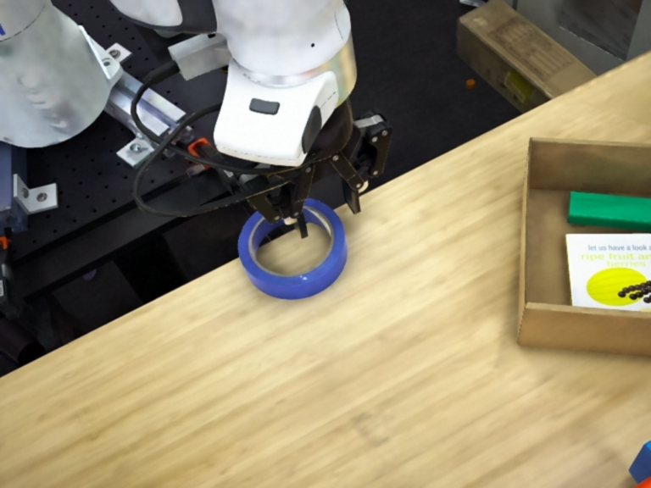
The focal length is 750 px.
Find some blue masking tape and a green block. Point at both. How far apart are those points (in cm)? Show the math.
Blue masking tape: pixel (280, 287), depth ≈ 68.9 cm
Green block: pixel (602, 209), depth ≈ 69.5 cm
Offset across the image ≈ 30.5 cm
Depth offset = 69.5 - 68.9 = 0.6 cm
Straight-line distance = √(offset across the image² + depth offset²) = √(30.5² + 0.6²) = 30.5 cm
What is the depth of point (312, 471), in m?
0.615
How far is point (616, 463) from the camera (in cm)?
58.7
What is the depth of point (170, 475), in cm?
62.8
